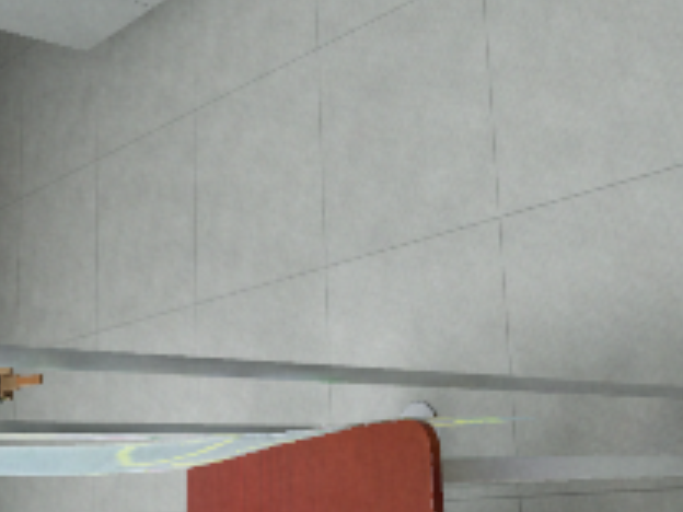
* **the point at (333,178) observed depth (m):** 2.9
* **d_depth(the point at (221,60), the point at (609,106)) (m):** 1.1
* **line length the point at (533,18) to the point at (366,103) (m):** 0.6
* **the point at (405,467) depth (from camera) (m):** 1.6
